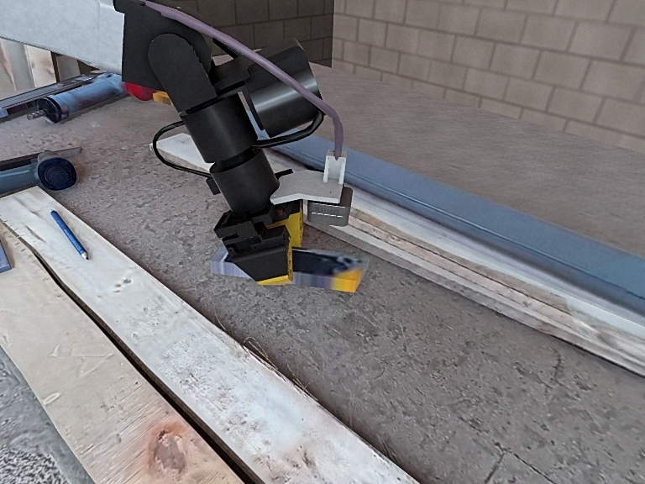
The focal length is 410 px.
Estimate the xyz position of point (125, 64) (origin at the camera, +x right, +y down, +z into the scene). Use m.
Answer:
(-0.151, -0.136, 0.316)

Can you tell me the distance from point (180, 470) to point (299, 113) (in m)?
0.312

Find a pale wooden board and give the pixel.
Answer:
(120,297)

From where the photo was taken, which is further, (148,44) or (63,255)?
(63,255)

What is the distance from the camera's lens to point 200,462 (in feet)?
1.083

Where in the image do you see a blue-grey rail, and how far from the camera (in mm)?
[493,231], 504 mm

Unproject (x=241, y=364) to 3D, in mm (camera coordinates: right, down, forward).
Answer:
(-80, 121, 407)

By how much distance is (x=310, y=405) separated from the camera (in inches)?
14.71

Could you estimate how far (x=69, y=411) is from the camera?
1.189 feet

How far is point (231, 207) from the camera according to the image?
1.359 ft

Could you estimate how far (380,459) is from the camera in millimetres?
337

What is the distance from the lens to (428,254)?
543mm

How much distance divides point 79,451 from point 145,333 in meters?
0.126

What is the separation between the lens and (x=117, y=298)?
47.6 cm

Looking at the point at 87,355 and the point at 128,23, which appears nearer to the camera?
the point at 128,23

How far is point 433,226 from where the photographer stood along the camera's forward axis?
0.546 metres

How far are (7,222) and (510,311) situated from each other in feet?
2.289

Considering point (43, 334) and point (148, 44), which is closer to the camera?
point (148, 44)

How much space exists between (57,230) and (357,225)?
1.400 feet
